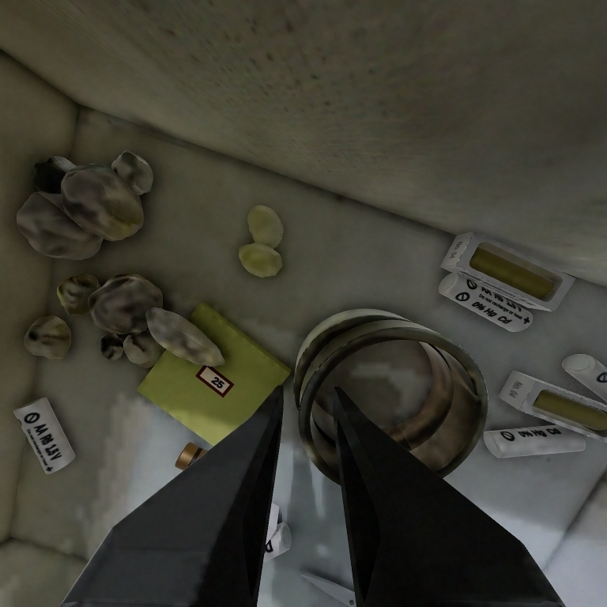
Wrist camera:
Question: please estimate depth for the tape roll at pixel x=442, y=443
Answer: About 0.109 m.

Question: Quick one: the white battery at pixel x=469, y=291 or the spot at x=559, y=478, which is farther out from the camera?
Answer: The spot at x=559, y=478.

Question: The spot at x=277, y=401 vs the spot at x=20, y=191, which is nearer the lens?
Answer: The spot at x=277, y=401.

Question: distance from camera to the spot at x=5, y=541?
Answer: About 0.164 m.

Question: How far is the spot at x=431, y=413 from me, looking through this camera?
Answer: About 0.129 m.

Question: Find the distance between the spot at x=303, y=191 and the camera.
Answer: About 0.123 m.

